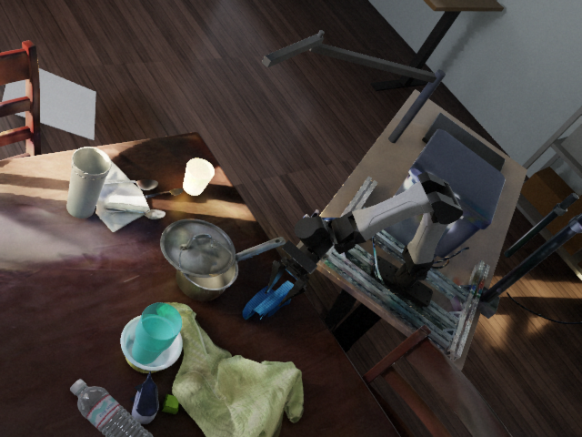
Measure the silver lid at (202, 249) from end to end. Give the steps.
True size ≈ 19.4 cm
Edge pixels: (161, 233), (233, 262)
Size in pixels = sqrt((233 - 161)^2 + (262 - 233)^2) = 78 px
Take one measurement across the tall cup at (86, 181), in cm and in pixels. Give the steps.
True size ≈ 7.7 cm
Edge pixels: (70, 180), (103, 184)
Size in pixels = sqrt((103 - 70)^2 + (184 - 180)^2) = 33 px
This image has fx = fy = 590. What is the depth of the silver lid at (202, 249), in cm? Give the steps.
Distance from the camera = focal length * true size / size in pixels = 590 * 19.4 / 78 = 146.7 cm
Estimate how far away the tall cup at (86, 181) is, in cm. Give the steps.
Distance from the camera = focal length * true size / size in pixels = 590 * 7.7 / 33 = 137.7 cm
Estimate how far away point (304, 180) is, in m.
3.10
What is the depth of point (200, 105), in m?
3.14
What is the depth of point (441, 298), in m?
1.83
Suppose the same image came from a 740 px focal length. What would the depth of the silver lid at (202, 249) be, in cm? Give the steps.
Distance from the camera = focal length * true size / size in pixels = 740 * 19.4 / 78 = 184.1 cm
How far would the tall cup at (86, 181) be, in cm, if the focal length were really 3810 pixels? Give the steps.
Distance from the camera = focal length * true size / size in pixels = 3810 * 7.7 / 33 = 889.0 cm
